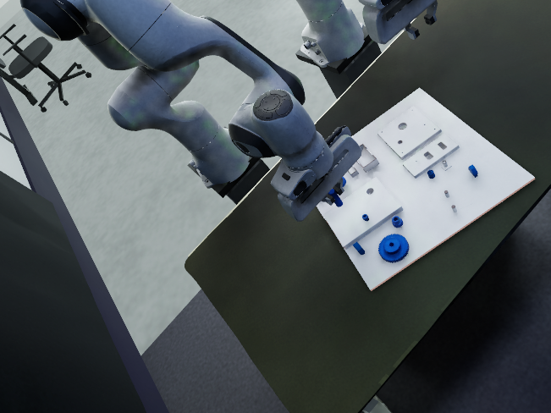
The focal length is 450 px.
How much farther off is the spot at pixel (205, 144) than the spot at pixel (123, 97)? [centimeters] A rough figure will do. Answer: 16 centimetres
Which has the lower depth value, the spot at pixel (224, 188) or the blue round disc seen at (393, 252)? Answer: The blue round disc seen at (393, 252)
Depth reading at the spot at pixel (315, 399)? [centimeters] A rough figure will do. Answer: 86 centimetres
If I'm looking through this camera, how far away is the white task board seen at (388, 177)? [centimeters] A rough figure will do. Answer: 103 centimetres
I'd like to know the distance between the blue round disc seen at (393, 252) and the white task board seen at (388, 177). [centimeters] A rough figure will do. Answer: 20 centimetres
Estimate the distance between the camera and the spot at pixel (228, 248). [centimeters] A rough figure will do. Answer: 116 centimetres
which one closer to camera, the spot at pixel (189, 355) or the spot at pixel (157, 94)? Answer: The spot at pixel (157, 94)
